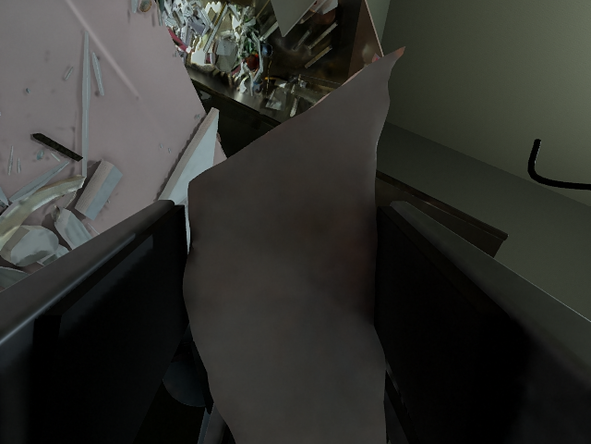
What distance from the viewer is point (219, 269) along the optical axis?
0.087 metres

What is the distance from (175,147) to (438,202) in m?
0.488

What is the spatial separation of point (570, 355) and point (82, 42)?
1.215 feet

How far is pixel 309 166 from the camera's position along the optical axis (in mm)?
85

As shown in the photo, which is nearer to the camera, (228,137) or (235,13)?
(228,137)

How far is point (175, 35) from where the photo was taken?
1.308 metres

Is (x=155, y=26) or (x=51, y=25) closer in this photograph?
(x=51, y=25)

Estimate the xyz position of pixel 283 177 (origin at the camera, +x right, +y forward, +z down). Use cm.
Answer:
(-0.2, 8.5, -1.0)

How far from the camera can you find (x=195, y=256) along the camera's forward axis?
0.279 ft

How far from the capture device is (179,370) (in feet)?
0.661

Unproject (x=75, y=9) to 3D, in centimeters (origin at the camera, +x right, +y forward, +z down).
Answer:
(-16.4, 29.4, -15.8)

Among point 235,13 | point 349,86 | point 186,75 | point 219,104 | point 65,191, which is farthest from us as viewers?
point 235,13

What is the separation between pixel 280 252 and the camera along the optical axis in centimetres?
9.0

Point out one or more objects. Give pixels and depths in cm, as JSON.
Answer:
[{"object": "curved strip", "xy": [45, 192], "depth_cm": 33.7}, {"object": "small block", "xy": [112, 177], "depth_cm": 38.8}, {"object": "thin strip", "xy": [87, 92], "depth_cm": 32.9}, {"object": "pale chunk", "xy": [21, 249], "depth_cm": 33.6}]

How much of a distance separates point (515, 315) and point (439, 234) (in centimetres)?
2.6

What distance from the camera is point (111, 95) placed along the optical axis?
358 mm

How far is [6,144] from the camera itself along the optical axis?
296mm
